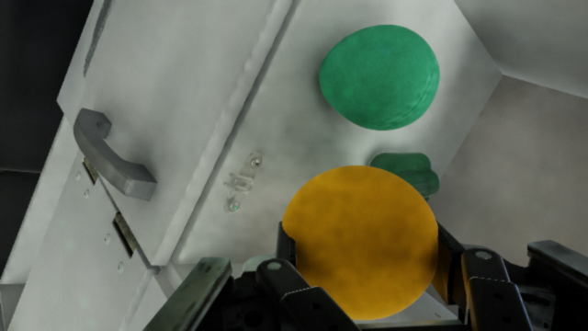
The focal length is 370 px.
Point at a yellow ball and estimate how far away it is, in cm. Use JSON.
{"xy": [364, 220], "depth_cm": 13.0}
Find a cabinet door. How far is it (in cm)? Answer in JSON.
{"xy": [164, 118], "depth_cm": 24.3}
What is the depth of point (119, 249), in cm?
24.9
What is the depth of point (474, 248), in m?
0.126
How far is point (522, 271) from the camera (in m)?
0.122
